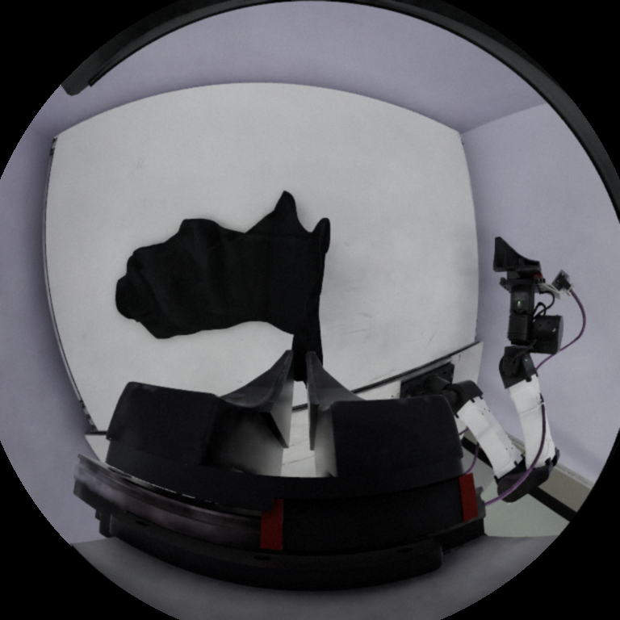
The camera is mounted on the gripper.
When you look at this photo, can you tell me which of the two, the point at (399, 93) or the point at (517, 201), is positioned farther away from the camera that took it?
(a) the point at (517, 201)
(b) the point at (399, 93)
-> a
When you look at this photo, can you tell me which of the two, the point at (116, 242) or the point at (564, 327), is positioned farther away from the camera that took it?
(a) the point at (116, 242)
(b) the point at (564, 327)
-> b
When you look at this photo, can you tell me which of the two, the point at (163, 285) or the point at (296, 383), is positioned farther away from the camera that took it?
(a) the point at (163, 285)
(b) the point at (296, 383)
-> b
Compute the depth of the point at (219, 363) in camera coordinates.
(a) 16 inches
(b) 4 inches
(c) 2 inches
(d) 8 inches
-> a
How far is the point at (296, 383) located from the point at (399, 93)?
(a) 190 inches
(b) 102 inches
(c) 29 inches
(d) 55 inches
-> c
